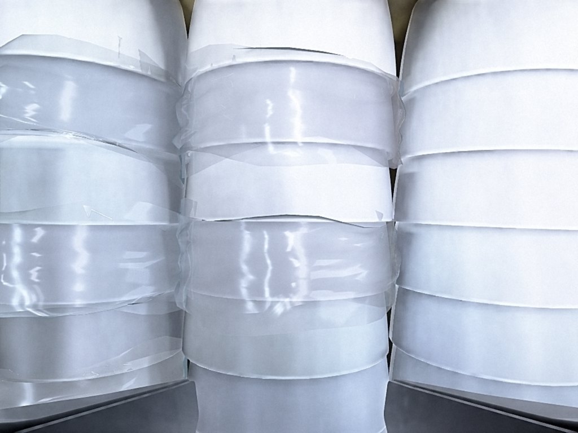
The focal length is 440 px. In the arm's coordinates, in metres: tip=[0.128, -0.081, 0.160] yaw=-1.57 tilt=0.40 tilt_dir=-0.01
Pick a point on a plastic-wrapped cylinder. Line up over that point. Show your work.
Plastic-wrapped cylinder: pixel (238, 278)
Where the gripper would land: (289, 309)
Error right in the image ≈ -0.023 m
Error up in the image ≈ 0.012 m
Image right, in the arm's axes = (cos(yaw), sin(yaw)) = (cos(-1.57), sin(-1.57)) = (0.001, -1.000)
Image up, in the arm's axes = (-sin(yaw), cos(yaw)) = (1.000, 0.001)
Move = error right × image right + error up × image up = -0.023 × (0.001, -1.000) + 0.012 × (1.000, 0.001) = (0.012, 0.023) m
Goal = tip + move = (0.128, -0.081) + (0.012, 0.023) = (0.140, -0.058) m
Length of the move = √(0.012² + 0.023²) = 0.026 m
Lined up before the move (within 0.02 m)? 0.026 ≥ 0.02, so no
